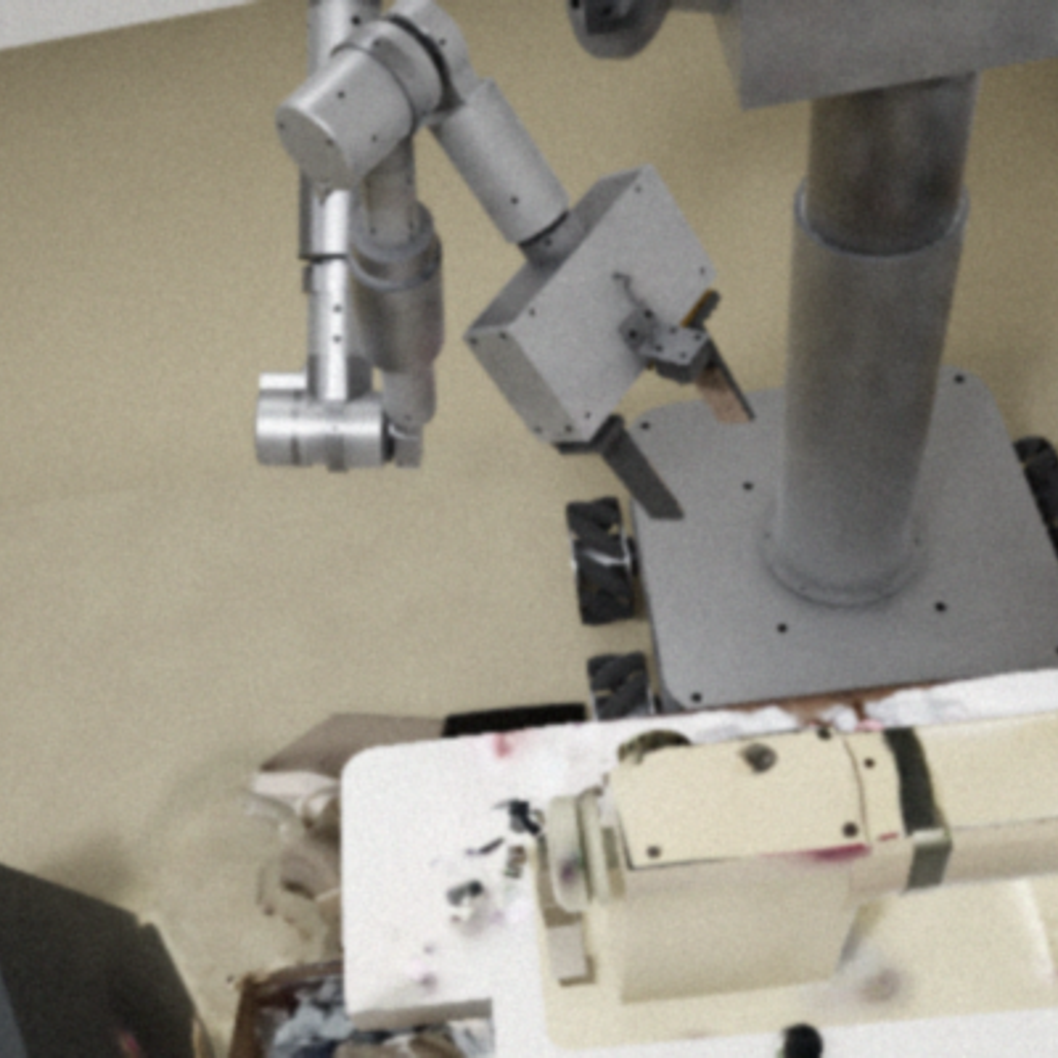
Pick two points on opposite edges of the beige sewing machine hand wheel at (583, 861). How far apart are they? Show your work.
Physical size ~ 6.8 cm
Edges: (574, 796), (590, 904)
Size in pixels = sqrt((590 - 574)**2 + (904 - 796)**2) = 109 px
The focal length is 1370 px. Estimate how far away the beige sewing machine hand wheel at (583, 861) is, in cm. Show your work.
Distance from the camera = focal length * physical size / size in pixels = 1370 * 6.8 / 109 = 85.5 cm
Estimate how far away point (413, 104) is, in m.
0.695
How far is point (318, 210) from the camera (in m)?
1.001
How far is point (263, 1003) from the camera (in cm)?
167.6
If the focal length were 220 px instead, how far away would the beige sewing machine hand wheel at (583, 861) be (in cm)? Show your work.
Distance from the camera = focal length * physical size / size in pixels = 220 * 6.8 / 109 = 13.7 cm
